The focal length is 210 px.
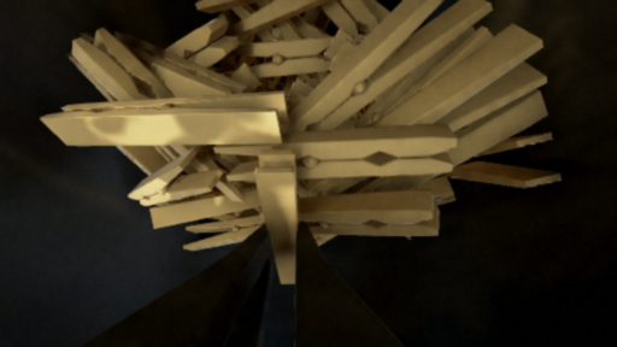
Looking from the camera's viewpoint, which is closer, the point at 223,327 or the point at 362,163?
the point at 223,327

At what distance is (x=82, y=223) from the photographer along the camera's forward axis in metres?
0.11

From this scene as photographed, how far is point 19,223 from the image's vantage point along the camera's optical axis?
0.296ft

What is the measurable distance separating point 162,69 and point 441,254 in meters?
0.15

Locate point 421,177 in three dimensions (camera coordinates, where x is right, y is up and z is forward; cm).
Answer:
(4.4, -0.2, 8.3)

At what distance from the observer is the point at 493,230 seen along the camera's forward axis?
9.0 centimetres

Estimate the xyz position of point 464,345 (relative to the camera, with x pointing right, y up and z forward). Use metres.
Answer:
(0.065, -0.071, 0.088)

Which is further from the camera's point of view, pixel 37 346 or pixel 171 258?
pixel 171 258

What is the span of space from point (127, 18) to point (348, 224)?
0.469ft

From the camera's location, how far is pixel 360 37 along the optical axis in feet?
0.27

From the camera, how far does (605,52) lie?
46 mm

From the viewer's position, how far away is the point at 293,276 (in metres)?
0.10

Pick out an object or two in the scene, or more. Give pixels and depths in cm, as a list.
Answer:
- clothespin [277, 187]: 5.9 cm

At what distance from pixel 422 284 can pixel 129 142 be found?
0.15 m

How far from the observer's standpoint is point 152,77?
0.08 meters

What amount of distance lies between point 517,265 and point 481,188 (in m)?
0.04

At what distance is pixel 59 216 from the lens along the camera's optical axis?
0.10 metres
